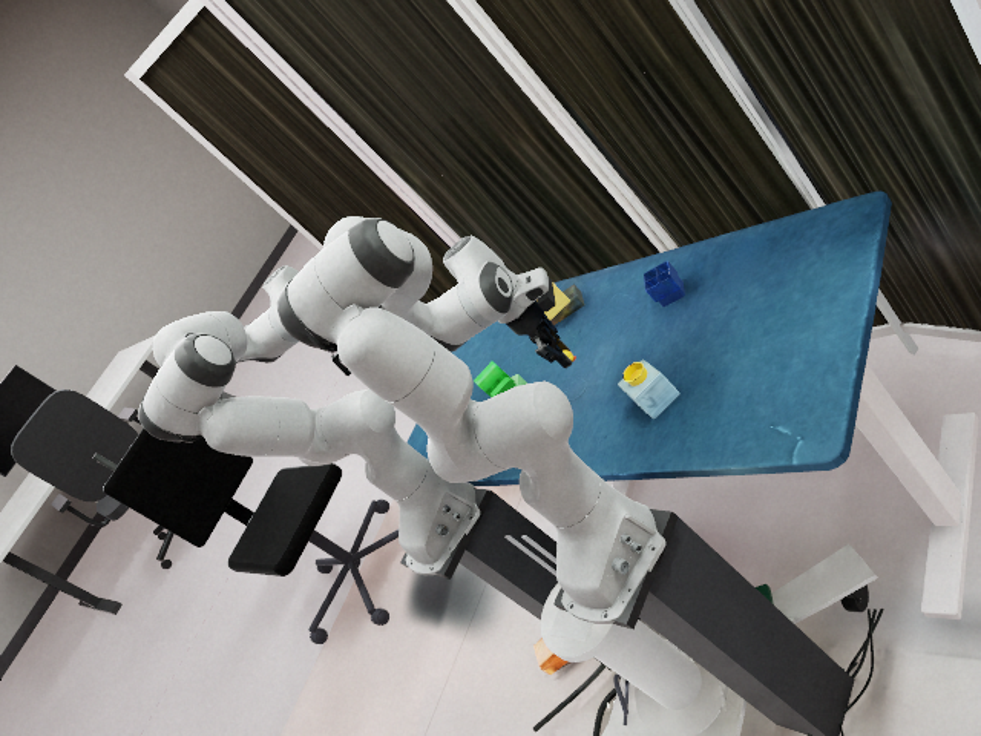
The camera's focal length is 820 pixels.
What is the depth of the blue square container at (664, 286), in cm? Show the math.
Real size ≈ 8.5 cm
Opposite edges: (654, 268), (673, 301)
Size in pixels = sqrt((673 - 654)^2 + (301 - 268)^2) = 38 px
Distance from the camera = focal length * real size / size in pixels = 820 * 8.5 / 38 = 183.4 cm
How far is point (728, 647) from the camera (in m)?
1.474
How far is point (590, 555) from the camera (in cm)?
131.1
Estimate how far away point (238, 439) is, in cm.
140.9
